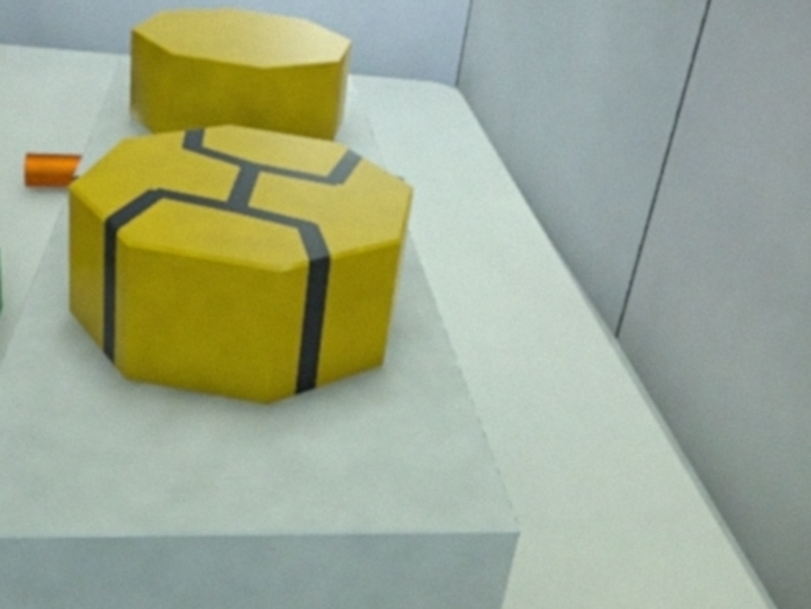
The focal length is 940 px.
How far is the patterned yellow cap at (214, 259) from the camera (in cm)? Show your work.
Physical size ≈ 3.7 cm
Edge pixels: (68, 236), (398, 289)
Apparent size = √((398 − 68)² + (289 − 236)²) = 334 px
Depth = focal length × physical size / apparent size = 940 × 3.7 / 334 = 10.4 cm
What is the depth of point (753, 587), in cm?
34.4
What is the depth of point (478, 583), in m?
0.090
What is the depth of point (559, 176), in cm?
58.0
